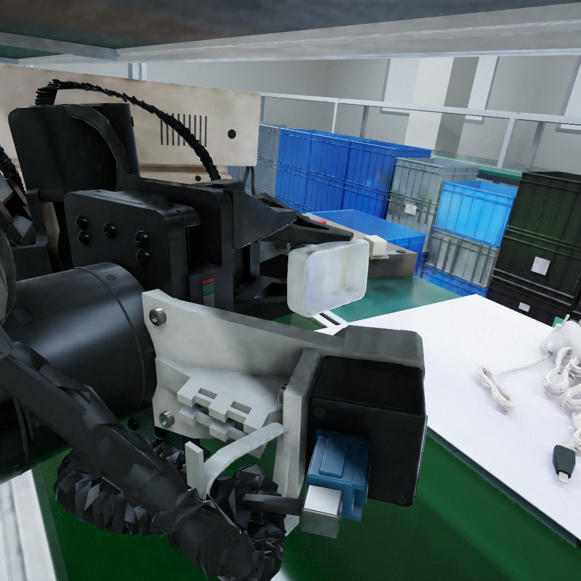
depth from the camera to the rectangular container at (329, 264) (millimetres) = 280
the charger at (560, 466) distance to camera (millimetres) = 419
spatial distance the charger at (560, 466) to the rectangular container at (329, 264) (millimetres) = 329
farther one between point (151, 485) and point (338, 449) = point (338, 449)
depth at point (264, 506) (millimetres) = 89
